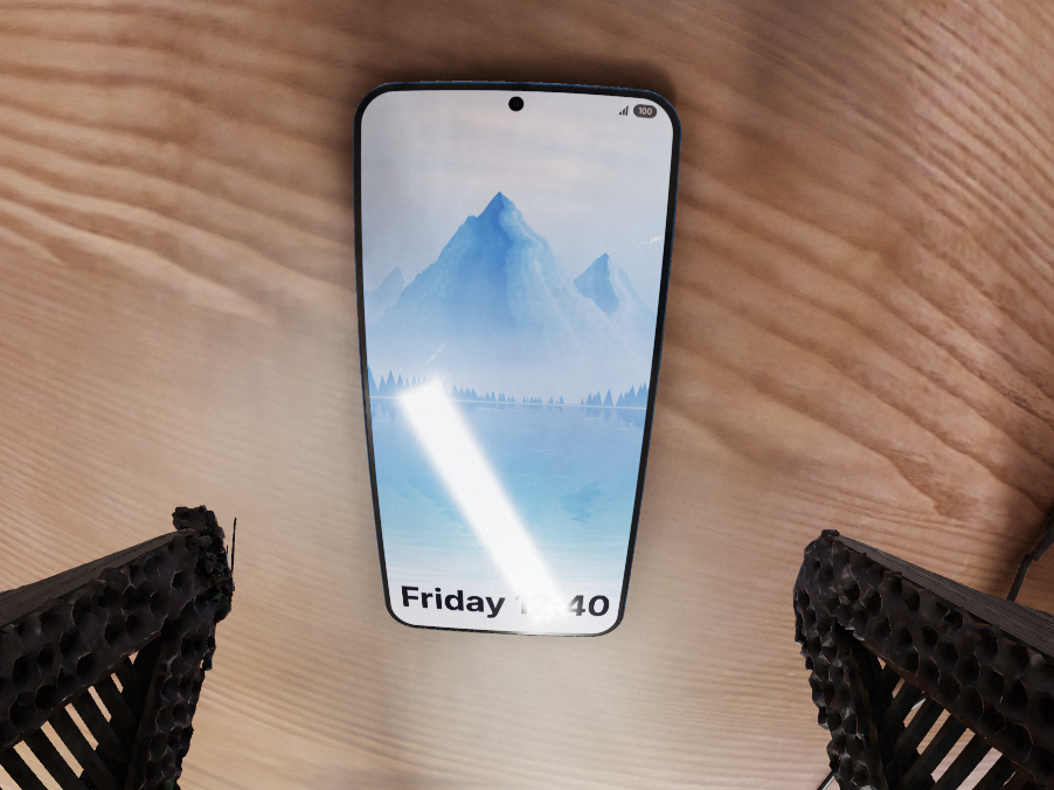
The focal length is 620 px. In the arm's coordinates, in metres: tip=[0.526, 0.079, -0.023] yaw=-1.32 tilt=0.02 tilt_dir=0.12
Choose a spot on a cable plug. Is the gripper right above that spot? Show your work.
Cable plug: pixel (1052, 527)
Spot straight below the gripper: (516, 398)
Offset right in the image ≈ 0.217 m
Offset up in the image ≈ -0.053 m
Image right, in the arm's axes = (cos(yaw), sin(yaw)) = (cos(-1.32), sin(-1.32)) = (0.248, -0.969)
Image up, in the arm's axes = (-sin(yaw), cos(yaw)) = (0.969, 0.248)
Move = offset right × image right + offset up × image up = 0.217 × (0.248, -0.969) + (-0.053) × (0.969, 0.248) = (0.002, -0.223) m
New position = tip + move = (0.526, 0.079) + (0.002, -0.223) = (0.528, -0.144) m
Length of the move = √(0.002² + (-0.223)²) = 0.223 m
Lined up (within 0.02 m)? 0.223 ≥ 0.02, so no
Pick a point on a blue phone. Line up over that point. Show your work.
Blue phone: pixel (517, 409)
Spot straight below the gripper: (516, 398)
Offset right in the image ≈ 0.000 m
Offset up in the image ≈ -0.003 m
Image right, in the arm's axes = (cos(yaw), sin(yaw)) = (cos(-1.32), sin(-1.32)) = (0.248, -0.969)
Image up, in the arm's axes = (-sin(yaw), cos(yaw)) = (0.969, 0.248)
Move = offset right × image right + offset up × image up = 0.000 × (0.248, -0.969) + (-0.003) × (0.969, 0.248) = (-0.003, -0.001) m
New position = tip + move = (0.526, 0.079) + (-0.003, -0.001) = (0.523, 0.078) m
Length of the move = √((-0.003)² + (-0.001)²) = 0.003 m
Lined up to begin with (within 0.02 m)? 0.003 < 0.02, so yes
